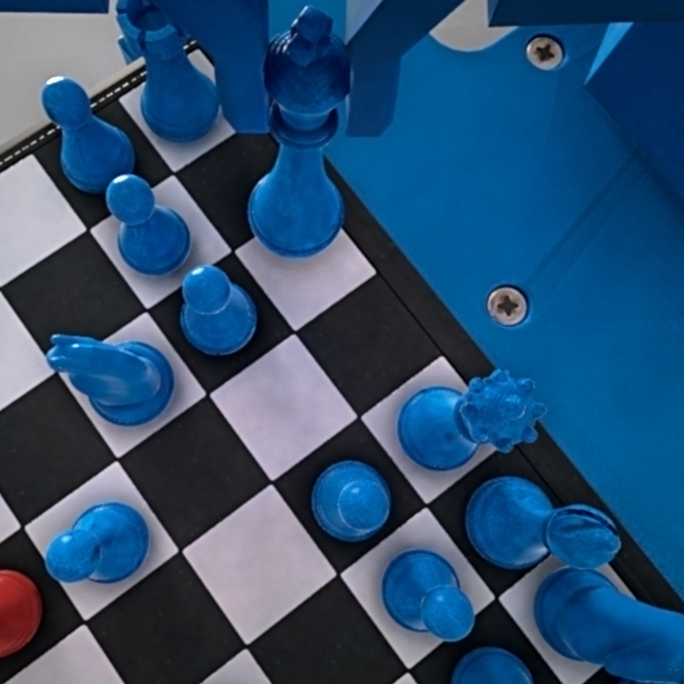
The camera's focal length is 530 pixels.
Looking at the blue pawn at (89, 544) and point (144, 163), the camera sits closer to the blue pawn at (89, 544).
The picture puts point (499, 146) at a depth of 0.131 m.
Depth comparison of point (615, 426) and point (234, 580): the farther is point (615, 426).
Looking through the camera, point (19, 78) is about 0.135 m away.
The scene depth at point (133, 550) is 0.089 m.
